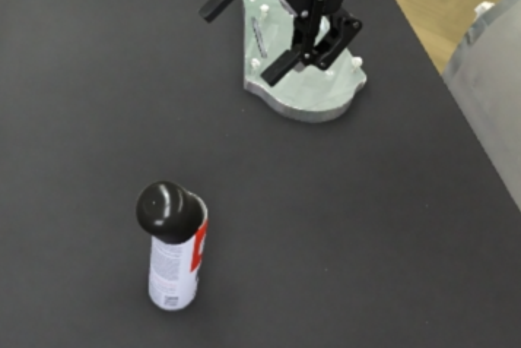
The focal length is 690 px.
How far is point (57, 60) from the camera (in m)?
1.012
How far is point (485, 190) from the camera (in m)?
0.927
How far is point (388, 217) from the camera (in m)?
0.874
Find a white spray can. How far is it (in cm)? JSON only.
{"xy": [180, 268], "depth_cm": 68.7}
